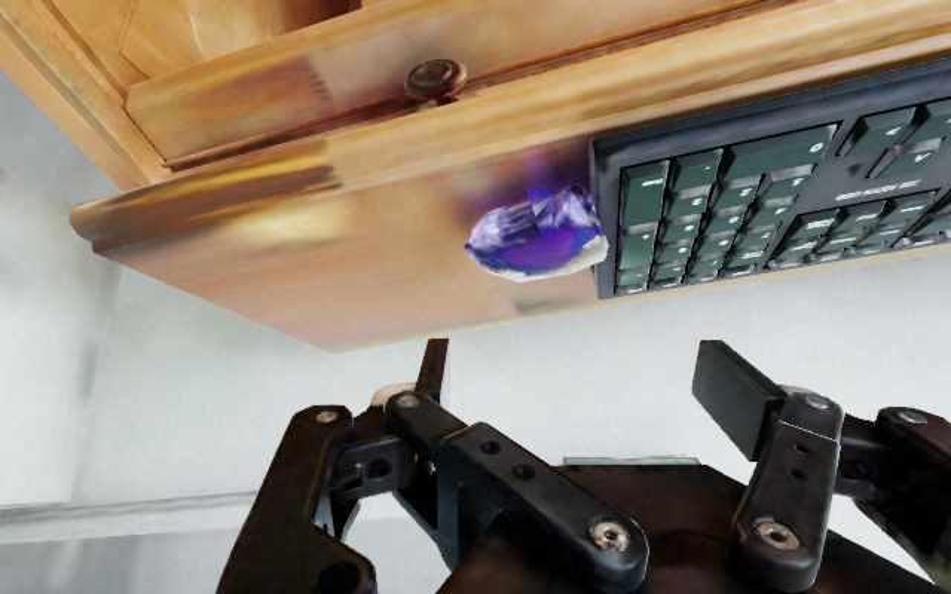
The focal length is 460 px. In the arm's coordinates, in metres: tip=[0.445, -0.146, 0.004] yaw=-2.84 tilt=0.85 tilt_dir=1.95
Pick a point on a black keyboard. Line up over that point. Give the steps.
Black keyboard: pixel (847, 158)
Spot straight below the gripper: (537, 175)
Offset right in the image ≈ 0.119 m
Offset up in the image ≈ 0.021 m
Image right, in the arm's axes = (cos(yaw), sin(yaw)) = (cos(-2.84), sin(-2.84)) = (-0.955, -0.297)
Image up, in the arm's axes = (-sin(yaw), cos(yaw)) = (0.297, -0.955)
Move = offset right × image right + offset up × image up = 0.119 × (-0.955, -0.297) + 0.021 × (0.297, -0.955) = (-0.107, -0.055) m
Goal = tip + move = (0.445, -0.146) + (-0.107, -0.055) = (0.338, -0.201) m
Distance to move = √((-0.107)² + (-0.055)²) = 0.120 m
Lined up already (within 0.02 m)? 0.120 ≥ 0.02, so no
